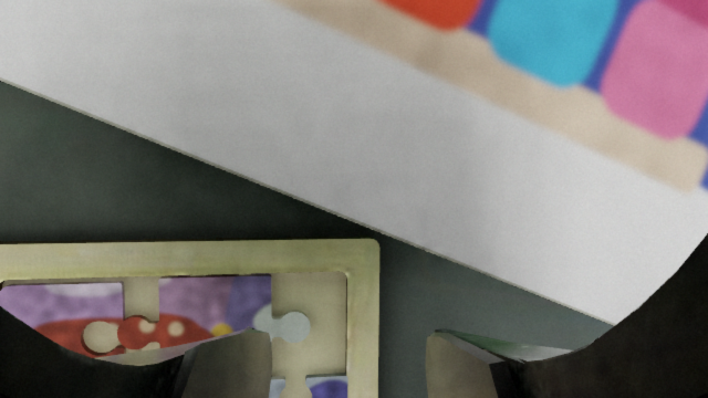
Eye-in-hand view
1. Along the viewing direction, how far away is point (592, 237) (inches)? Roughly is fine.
4
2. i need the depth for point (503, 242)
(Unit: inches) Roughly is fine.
4
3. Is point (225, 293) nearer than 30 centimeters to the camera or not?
Yes.
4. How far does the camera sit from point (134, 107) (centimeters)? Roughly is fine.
9
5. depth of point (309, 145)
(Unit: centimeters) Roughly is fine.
9
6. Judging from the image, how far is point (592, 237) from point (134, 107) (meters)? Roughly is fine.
0.09
